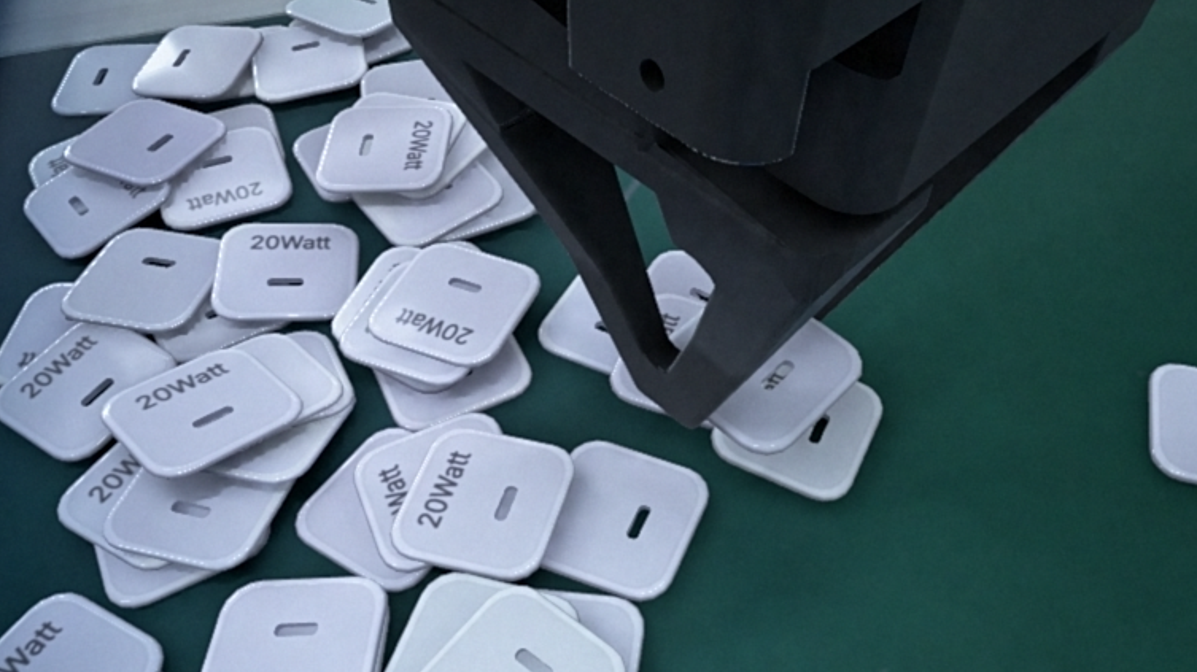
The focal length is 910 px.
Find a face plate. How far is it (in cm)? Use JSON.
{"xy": [313, 75], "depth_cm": 25.8}
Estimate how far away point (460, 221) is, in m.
0.225
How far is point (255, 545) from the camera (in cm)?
17.8
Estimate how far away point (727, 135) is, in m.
0.066
